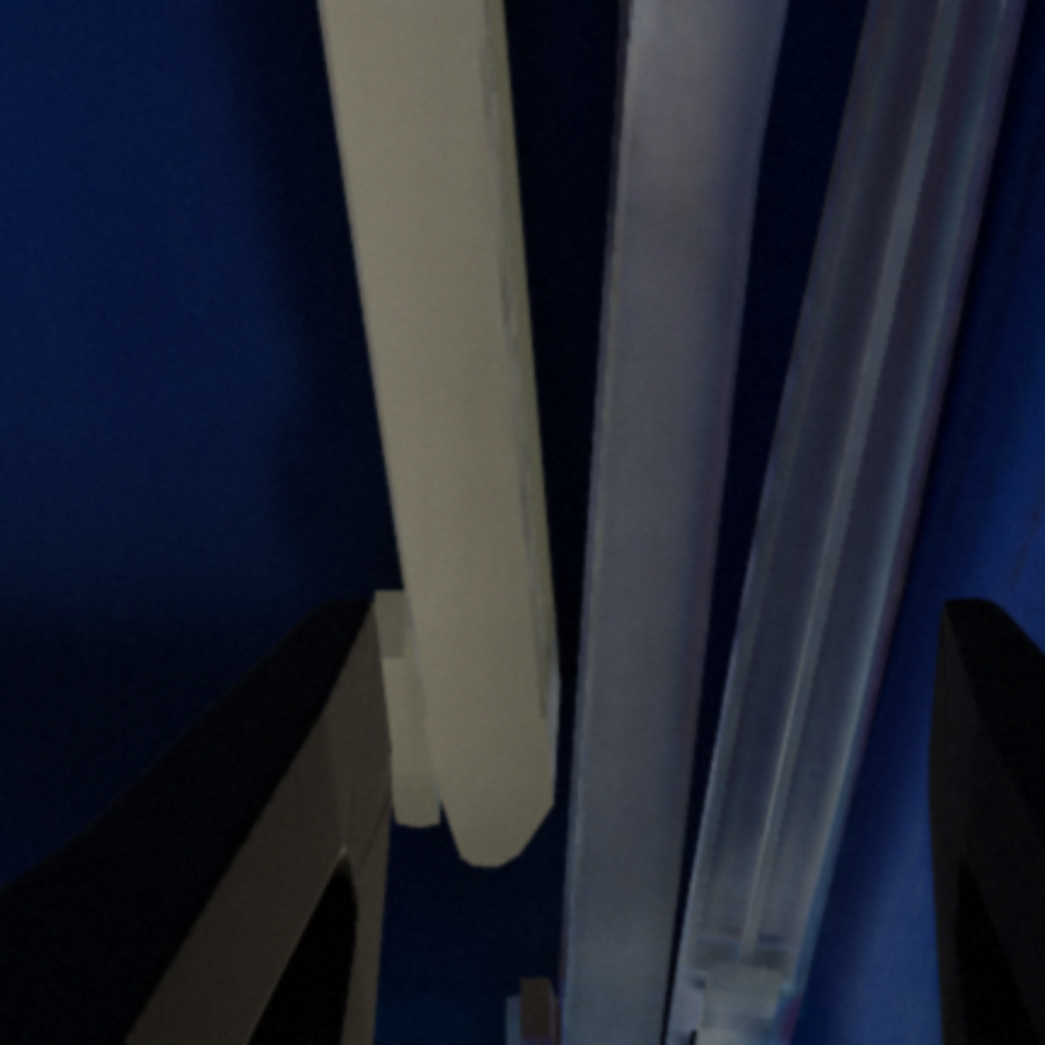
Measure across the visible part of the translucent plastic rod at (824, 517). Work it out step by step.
Actual size ≈ 1.5 cm
Endpoints: (760, 504), (914, 536)
Size in pixels = √((914 - 760)² + (536 - 504)²) = 157 px
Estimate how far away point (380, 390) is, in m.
0.199
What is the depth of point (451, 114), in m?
0.173
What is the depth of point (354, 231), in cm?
18.3
